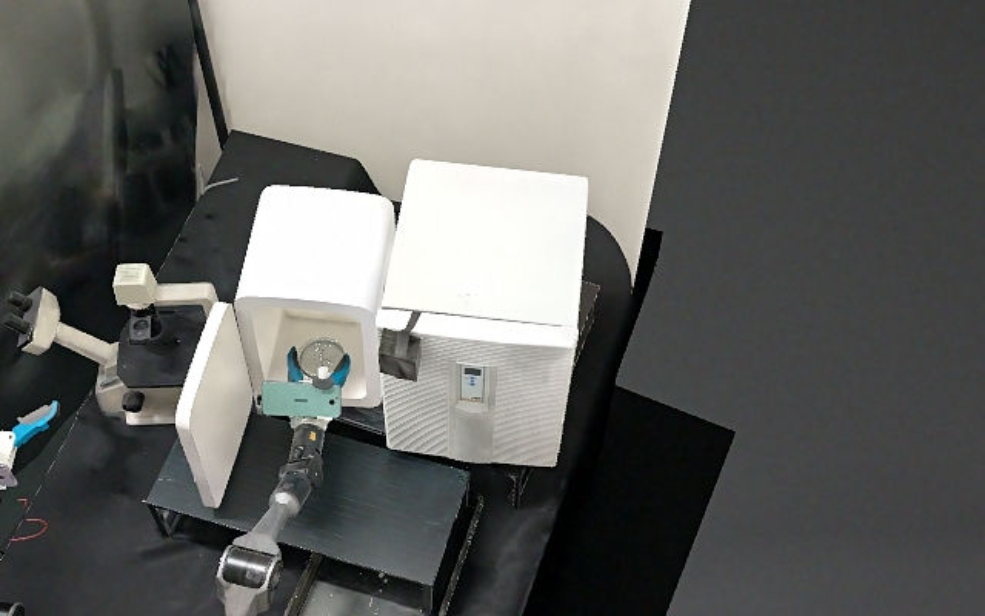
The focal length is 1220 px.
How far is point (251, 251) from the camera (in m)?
2.27
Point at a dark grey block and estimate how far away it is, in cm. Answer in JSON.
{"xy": [385, 354], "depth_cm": 203.0}
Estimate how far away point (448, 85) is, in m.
2.80
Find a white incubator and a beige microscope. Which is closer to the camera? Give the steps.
White incubator: at (479, 313), depth ~ 208.3 cm
Beige microscope: at (130, 379), depth ~ 251.3 cm
Comparison: 208.3 < 251.3
Answer: white incubator
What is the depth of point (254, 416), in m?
2.50
